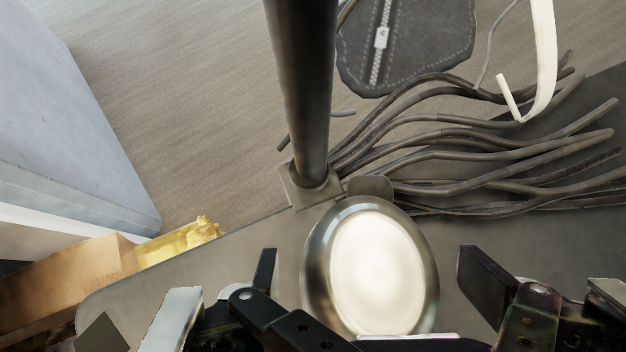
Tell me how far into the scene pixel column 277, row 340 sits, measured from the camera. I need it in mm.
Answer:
About 86 millimetres from the camera.
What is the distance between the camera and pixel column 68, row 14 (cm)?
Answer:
The depth is 117.1 centimetres.
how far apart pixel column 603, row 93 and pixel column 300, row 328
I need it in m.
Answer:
It comes to 0.275 metres.
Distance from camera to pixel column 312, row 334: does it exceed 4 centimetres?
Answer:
yes
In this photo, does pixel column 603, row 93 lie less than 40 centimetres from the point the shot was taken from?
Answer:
yes
